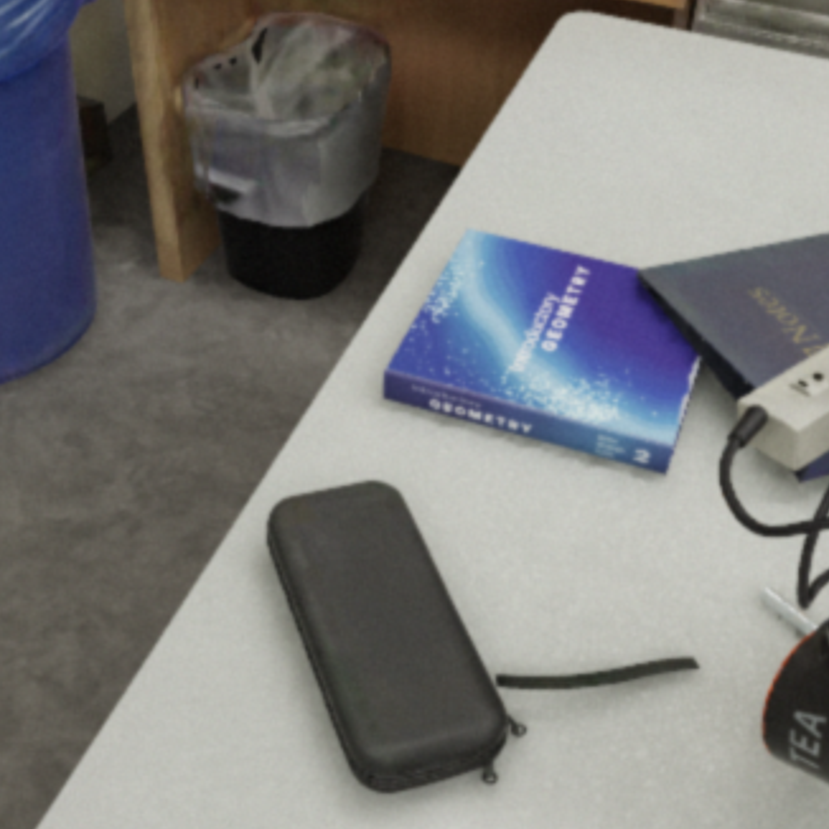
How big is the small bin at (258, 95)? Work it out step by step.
Actual size ≈ 49.1 cm
Edges: (256, 291), (295, 10)
Size in the image = √((295 − 256)² + (291 − 10)²) = 284 px
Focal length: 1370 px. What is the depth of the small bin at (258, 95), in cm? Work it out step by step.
Distance = focal length × actual size ÷ size in the image = 1370 × 49.1 ÷ 284 = 236.9 cm
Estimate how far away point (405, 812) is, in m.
0.833
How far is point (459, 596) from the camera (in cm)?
95.9
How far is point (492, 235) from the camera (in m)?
1.228
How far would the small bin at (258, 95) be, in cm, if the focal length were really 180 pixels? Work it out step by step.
Distance = focal length × actual size ÷ size in the image = 180 × 49.1 ÷ 284 = 31.1 cm
